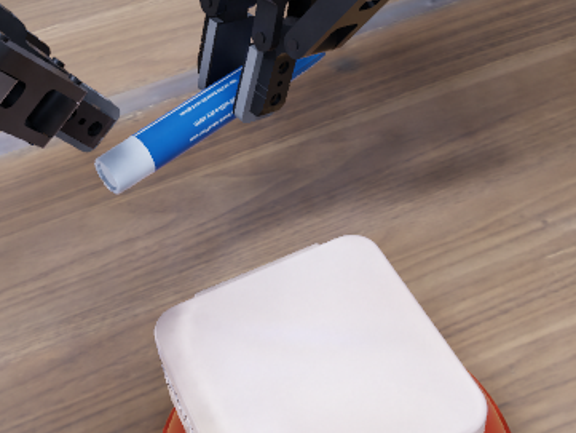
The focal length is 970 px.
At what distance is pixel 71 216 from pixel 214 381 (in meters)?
0.23

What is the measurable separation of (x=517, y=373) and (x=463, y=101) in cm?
19.0

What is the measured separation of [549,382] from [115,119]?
24.4cm

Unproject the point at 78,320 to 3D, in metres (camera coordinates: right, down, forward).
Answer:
(-0.109, 0.054, 0.509)

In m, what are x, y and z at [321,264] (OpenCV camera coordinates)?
(0.013, 0.019, 0.393)

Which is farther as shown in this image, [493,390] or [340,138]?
[340,138]

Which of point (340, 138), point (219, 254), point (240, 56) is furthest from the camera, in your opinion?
point (340, 138)

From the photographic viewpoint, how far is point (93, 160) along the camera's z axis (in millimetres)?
583

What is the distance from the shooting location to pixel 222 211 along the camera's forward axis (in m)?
0.55

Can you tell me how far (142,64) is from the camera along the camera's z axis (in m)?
0.64

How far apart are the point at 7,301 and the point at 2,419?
7.1 centimetres

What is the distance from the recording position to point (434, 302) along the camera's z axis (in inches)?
19.89

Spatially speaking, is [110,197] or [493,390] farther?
[110,197]

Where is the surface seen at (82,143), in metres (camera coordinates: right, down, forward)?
(-0.077, -0.027, 0.360)

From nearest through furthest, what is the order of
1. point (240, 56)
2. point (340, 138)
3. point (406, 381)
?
point (406, 381), point (240, 56), point (340, 138)

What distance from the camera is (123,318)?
508 mm

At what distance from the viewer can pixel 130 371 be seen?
1.599ft

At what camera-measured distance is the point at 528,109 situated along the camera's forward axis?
0.59m

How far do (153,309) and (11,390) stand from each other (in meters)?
0.08

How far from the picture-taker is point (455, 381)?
14.06 inches

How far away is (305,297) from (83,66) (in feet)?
1.06

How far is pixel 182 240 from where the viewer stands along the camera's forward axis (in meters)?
0.54

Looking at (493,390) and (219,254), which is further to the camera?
(219,254)
